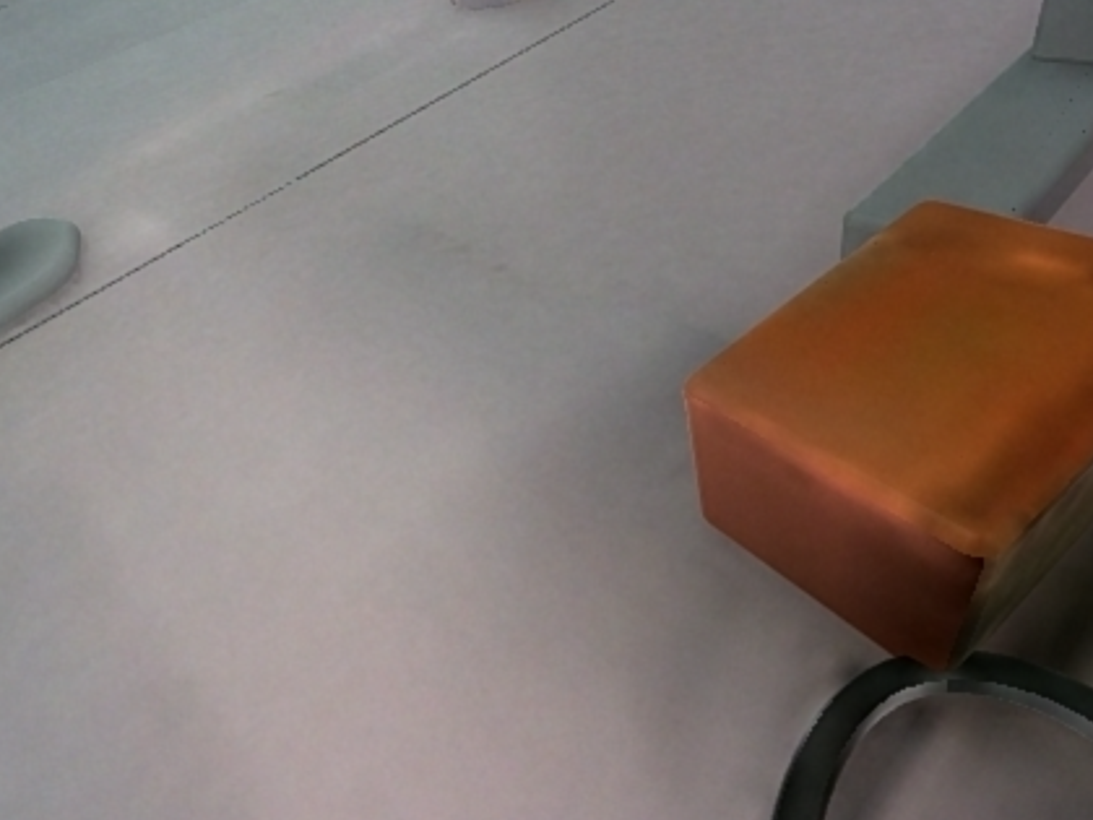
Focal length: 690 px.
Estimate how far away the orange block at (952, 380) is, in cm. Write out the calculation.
Physical size ≈ 14.1 cm
Edge pixels: (779, 574), (1084, 234)
Size in pixels = √((1084 - 779)² + (574 - 234)²) = 457 px
Depth = focal length · physical size / size in pixels = 690 · 14.1 / 457 = 21.3 cm
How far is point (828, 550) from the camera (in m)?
0.194
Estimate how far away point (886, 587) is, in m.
0.183
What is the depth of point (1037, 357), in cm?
18.3
